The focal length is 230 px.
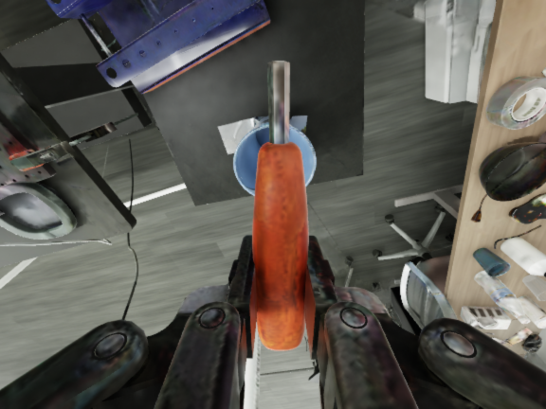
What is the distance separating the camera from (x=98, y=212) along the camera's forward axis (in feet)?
1.436

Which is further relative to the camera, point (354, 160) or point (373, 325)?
point (354, 160)

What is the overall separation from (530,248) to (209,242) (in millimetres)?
1712

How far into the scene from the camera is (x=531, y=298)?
102.3 cm

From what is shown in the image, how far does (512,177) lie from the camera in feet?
2.209

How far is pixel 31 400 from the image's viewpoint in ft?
0.121

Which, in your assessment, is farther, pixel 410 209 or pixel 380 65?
pixel 410 209

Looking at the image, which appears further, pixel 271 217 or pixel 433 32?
pixel 433 32

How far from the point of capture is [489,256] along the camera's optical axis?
0.807 m

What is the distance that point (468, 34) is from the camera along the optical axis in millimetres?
906

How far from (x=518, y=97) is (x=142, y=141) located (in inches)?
61.85

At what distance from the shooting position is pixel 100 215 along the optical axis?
17.38 inches

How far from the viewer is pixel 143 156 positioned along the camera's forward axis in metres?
1.398

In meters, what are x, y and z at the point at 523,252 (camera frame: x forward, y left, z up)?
(0.768, -0.854, -0.163)

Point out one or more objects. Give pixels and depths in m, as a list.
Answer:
- chair [417,289]: 1.234 m

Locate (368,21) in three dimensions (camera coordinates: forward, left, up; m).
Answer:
(1.051, -0.439, 0.849)

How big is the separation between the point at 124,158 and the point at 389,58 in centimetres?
157.0

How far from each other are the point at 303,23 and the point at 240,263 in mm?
336
